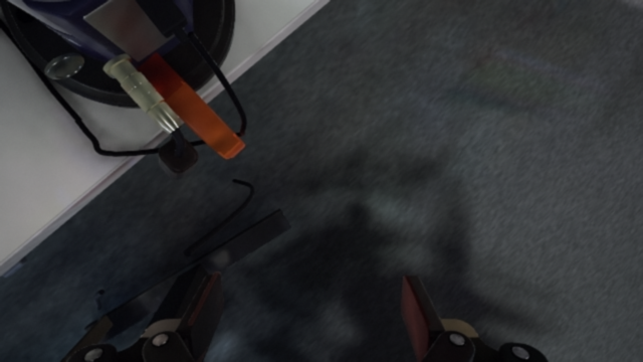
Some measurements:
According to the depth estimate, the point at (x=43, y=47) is 22 centimeters from the camera.
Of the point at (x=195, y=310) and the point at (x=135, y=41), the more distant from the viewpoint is the point at (x=135, y=41).
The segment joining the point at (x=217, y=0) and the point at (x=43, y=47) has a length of 12 centimeters.
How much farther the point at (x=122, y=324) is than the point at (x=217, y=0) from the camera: 73 centimeters.
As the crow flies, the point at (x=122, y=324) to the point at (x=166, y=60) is 102 centimeters.
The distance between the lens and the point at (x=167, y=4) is 16 centimeters.
